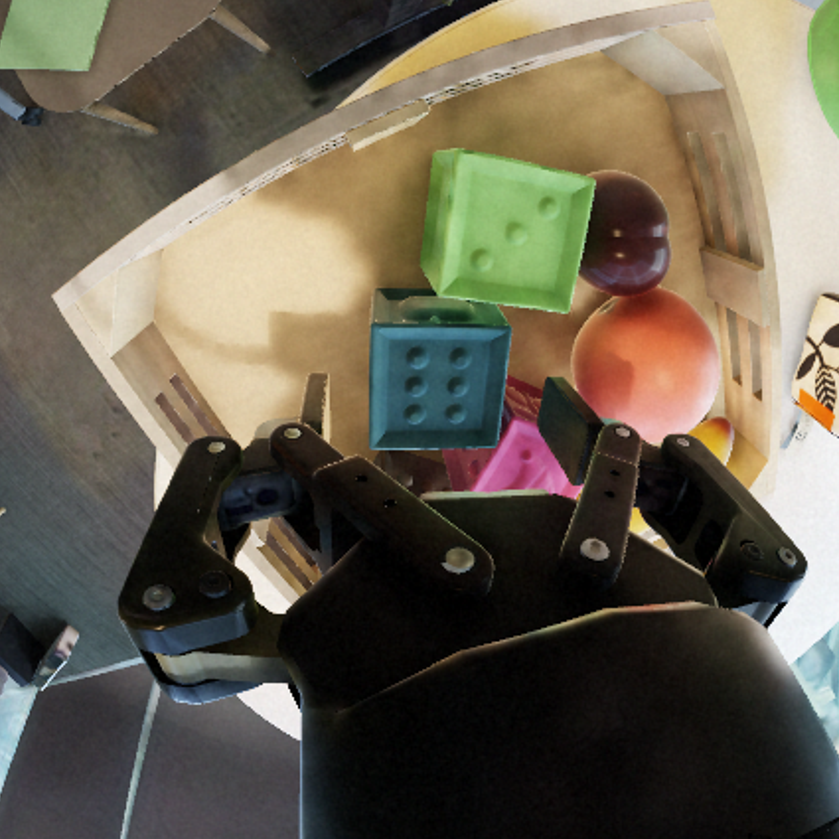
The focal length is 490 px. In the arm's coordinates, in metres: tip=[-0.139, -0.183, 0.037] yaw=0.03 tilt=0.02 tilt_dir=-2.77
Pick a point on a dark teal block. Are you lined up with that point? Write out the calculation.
Dark teal block: pixel (439, 385)
Going straight down, the gripper lands at: (430, 373)
Error right in the image ≈ 0.004 m
Error up in the image ≈ -0.005 m
Image right, in the arm's axes = (cos(yaw), sin(yaw)) = (cos(0.03), sin(0.03)) = (1.000, 0.030)
Image up, in the arm's axes = (-sin(yaw), cos(yaw)) = (-0.030, 1.000)
Move = error right × image right + error up × image up = 0.004 × (1.000, 0.030) + (-0.005) × (-0.030, 1.000) = (0.004, -0.005) m
New position = tip + move = (-0.139, -0.183) + (0.004, -0.005) = (-0.135, -0.188) m
Distance to move = √(0.004² + (-0.005)²) = 0.006 m
Lined up (within 0.02 m)? 0.006 < 0.02, so yes
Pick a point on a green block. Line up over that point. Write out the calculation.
Green block: pixel (486, 247)
Going straight down, the gripper lands at: (430, 373)
Error right in the image ≈ 0.019 m
Error up in the image ≈ 0.050 m
Image right, in the arm's axes = (cos(yaw), sin(yaw)) = (cos(0.03), sin(0.03)) = (1.000, 0.030)
Image up, in the arm's axes = (-sin(yaw), cos(yaw)) = (-0.030, 1.000)
Move = error right × image right + error up × image up = 0.019 × (1.000, 0.030) + 0.050 × (-0.030, 1.000) = (0.017, 0.051) m
New position = tip + move = (-0.139, -0.183) + (0.017, 0.051) = (-0.122, -0.132) m
Distance to move = √(0.017² + 0.051²) = 0.054 m
Lined up to begin with (within 0.02 m)? 0.054 ≥ 0.02, so no
